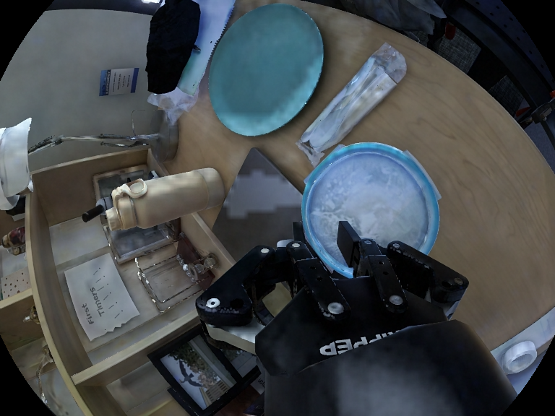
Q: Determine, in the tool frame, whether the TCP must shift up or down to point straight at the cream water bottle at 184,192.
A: down
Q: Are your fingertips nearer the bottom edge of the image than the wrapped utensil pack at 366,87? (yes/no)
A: Yes.
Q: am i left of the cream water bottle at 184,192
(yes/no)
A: No.
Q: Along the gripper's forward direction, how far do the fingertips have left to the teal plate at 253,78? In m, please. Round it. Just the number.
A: 0.24
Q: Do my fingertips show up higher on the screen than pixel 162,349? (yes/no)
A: Yes.
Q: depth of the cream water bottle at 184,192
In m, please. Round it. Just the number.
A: 0.38
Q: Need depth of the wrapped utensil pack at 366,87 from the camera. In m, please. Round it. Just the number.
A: 0.23
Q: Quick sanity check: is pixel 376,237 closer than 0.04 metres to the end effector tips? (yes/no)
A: No.
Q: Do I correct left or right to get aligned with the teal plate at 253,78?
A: left
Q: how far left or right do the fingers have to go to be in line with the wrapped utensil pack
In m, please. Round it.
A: right 0.09
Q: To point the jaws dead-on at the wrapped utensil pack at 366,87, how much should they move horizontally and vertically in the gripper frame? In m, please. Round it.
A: right 0.09 and up 0.15
